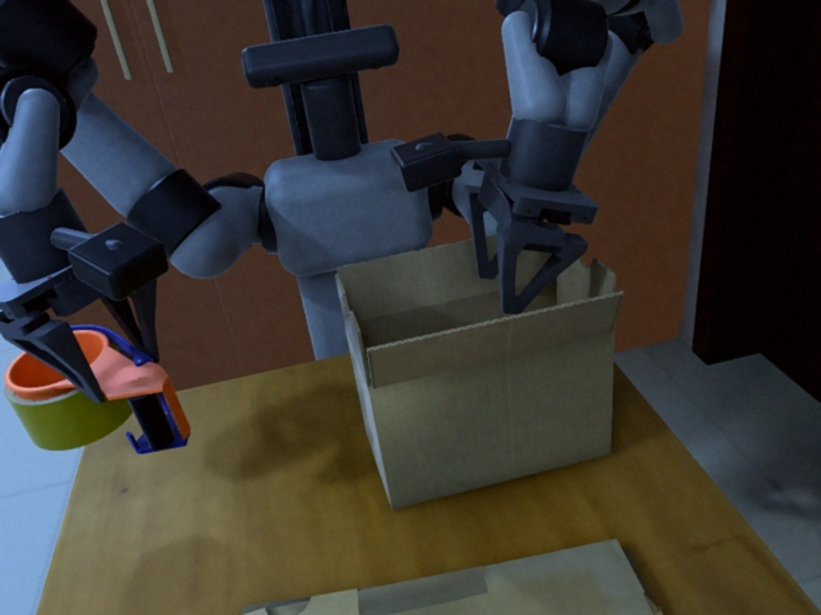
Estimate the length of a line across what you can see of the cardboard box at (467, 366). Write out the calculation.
True size: about 20.6 cm
Endpoints: (358, 389), (614, 336)
Size in the image = sqrt((614 - 358)^2 + (389 - 336)^2) = 261 px
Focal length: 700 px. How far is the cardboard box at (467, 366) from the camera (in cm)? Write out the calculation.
Distance = focal length * true size / size in the image = 700 * 20.6 / 261 = 55.2 cm
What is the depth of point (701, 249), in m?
1.808
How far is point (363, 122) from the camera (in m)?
0.957
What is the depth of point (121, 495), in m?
0.650
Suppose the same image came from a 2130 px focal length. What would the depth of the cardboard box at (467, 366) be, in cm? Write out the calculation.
Distance = focal length * true size / size in the image = 2130 * 20.6 / 261 = 168.1 cm
